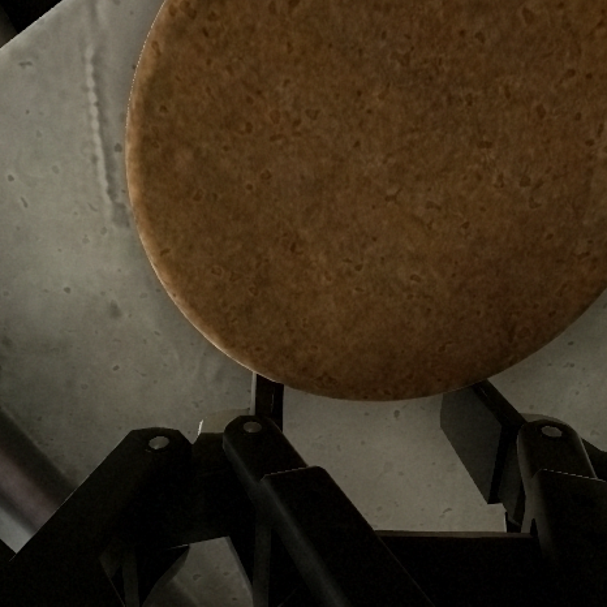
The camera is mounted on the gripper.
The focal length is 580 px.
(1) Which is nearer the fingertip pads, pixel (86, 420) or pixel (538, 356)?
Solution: pixel (538, 356)
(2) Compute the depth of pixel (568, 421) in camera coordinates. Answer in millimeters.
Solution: approx. 184 mm
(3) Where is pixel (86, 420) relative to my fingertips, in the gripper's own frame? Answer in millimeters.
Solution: left 84 mm, then down 16 mm, then forward 11 mm
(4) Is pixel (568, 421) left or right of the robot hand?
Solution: right
